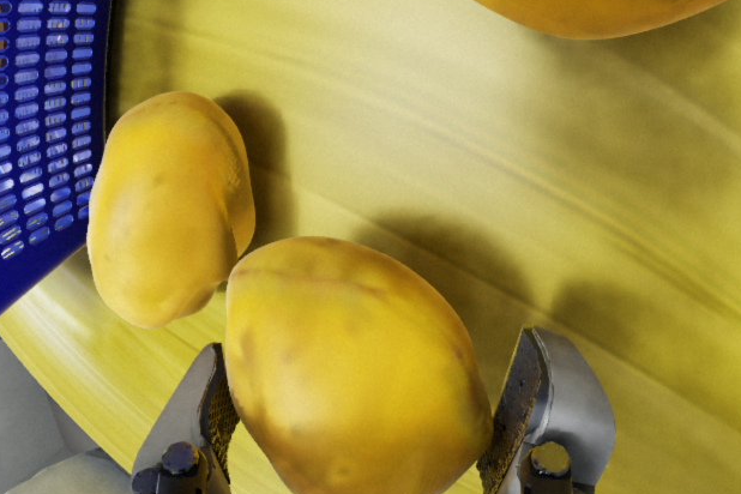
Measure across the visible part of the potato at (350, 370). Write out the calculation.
Actual size ≈ 5.8 cm
Endpoints: (245, 429), (455, 312)
Apparent size = √((455 - 245)² + (429 - 312)²) = 240 px
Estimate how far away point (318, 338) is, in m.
0.093
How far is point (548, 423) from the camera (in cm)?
8.0
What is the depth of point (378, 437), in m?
0.090
